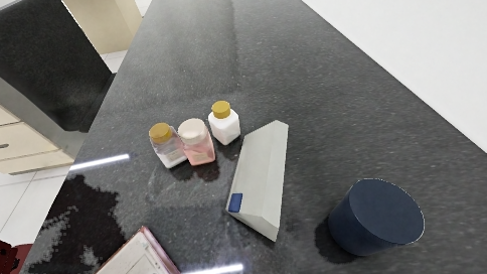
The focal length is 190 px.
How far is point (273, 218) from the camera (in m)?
0.177
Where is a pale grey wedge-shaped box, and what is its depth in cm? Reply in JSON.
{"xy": [269, 153], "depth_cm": 22.5}
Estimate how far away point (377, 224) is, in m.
0.154
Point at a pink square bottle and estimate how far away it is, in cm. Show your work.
Location: (202, 154)
Endpoints: (185, 153), (212, 142)
Apparent size = sqrt((212 - 185)^2 + (153 - 142)^2) = 29 px
Physical size: about 4.1 cm
Distance = focal length * physical size / apparent size = 190 * 4.1 / 29 = 26.9 cm
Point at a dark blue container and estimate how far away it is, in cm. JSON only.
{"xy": [343, 239], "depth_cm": 19.3}
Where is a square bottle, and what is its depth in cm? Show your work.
Location: (220, 130)
Endpoints: (211, 129), (239, 125)
Apparent size = sqrt((239 - 211)^2 + (129 - 125)^2) = 28 px
Physical size: about 4.6 cm
Distance = focal length * physical size / apparent size = 190 * 4.6 / 28 = 31.2 cm
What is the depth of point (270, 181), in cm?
20.0
